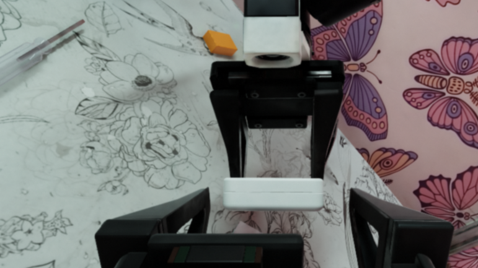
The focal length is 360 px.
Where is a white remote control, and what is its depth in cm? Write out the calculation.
Location: (258, 190)
Endpoints: (223, 194), (323, 195)
Size in the image = sqrt((323 - 223)^2 + (195 - 194)^2) = 100 px
Actual size: about 5.0 cm
Depth = focal length * actual size / size in the image = 360 * 5.0 / 100 = 18.0 cm
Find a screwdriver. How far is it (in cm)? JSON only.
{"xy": [15, 58], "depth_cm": 29.0}
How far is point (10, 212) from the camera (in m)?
0.244
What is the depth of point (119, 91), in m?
0.367
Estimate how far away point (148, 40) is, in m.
0.445
